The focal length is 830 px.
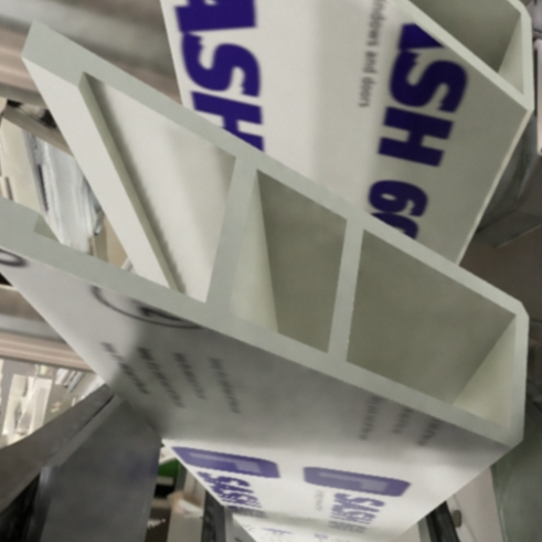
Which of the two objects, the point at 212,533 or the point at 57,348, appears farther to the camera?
the point at 57,348

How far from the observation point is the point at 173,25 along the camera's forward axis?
116 millimetres

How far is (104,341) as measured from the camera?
0.091m

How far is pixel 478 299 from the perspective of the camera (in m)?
0.112

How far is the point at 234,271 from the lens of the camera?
83mm

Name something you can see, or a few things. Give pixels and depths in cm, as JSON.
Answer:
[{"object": "white window profile", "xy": [401, 386], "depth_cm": 9.7}]

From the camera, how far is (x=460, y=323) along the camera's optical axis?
0.122m

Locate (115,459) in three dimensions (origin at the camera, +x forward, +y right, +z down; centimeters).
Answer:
(11.6, -2.1, 2.6)

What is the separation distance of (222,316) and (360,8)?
0.051 m

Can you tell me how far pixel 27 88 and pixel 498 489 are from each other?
0.121 meters

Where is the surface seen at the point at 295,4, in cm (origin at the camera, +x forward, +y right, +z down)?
(10.9, 0.3, -3.5)

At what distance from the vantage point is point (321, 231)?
0.327ft

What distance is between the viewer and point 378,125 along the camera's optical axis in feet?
0.442

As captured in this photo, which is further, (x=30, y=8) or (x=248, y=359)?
(x=30, y=8)

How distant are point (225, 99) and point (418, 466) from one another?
6.6 centimetres

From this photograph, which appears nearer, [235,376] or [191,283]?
[235,376]

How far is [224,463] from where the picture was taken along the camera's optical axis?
0.544 ft

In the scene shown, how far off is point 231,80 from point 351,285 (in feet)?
0.157
